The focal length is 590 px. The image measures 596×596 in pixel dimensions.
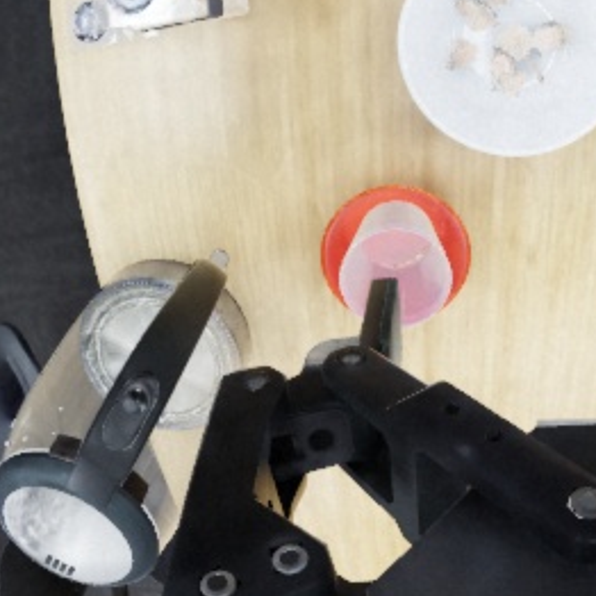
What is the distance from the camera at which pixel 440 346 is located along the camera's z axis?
513 mm

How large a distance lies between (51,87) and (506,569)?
4.720 feet

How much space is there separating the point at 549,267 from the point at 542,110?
13.9cm

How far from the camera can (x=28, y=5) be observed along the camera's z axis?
117.4 cm

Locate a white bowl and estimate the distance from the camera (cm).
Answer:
(469,101), 40.0 cm

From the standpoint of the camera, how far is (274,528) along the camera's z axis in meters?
0.079

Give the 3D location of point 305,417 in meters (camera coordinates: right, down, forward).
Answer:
(0.001, 0.023, 0.112)

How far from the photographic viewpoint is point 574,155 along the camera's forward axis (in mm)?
416

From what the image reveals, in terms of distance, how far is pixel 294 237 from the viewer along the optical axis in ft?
1.598

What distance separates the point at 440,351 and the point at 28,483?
35.6 cm

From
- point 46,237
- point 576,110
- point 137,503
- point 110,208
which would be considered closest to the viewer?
point 137,503

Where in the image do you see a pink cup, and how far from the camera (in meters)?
(378, 253), 0.471 meters

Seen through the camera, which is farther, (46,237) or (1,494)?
(46,237)

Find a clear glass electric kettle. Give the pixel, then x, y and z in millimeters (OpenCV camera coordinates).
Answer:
(133, 435), at (-91, 69, 306)

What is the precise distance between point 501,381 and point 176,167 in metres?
0.345

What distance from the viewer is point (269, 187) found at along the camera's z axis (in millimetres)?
471

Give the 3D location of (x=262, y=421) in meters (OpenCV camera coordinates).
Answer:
(-0.007, 0.021, 0.102)

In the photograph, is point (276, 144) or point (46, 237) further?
point (46, 237)

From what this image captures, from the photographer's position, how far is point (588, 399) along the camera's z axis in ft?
1.688

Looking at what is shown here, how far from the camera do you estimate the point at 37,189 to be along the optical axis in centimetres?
137.8
